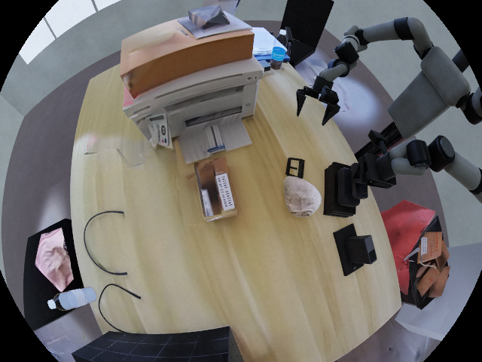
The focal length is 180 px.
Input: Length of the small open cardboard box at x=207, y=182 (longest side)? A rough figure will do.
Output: 17 cm
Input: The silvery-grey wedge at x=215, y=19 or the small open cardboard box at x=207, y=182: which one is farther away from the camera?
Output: the small open cardboard box
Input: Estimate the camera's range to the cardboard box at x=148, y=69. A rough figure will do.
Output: 32 cm
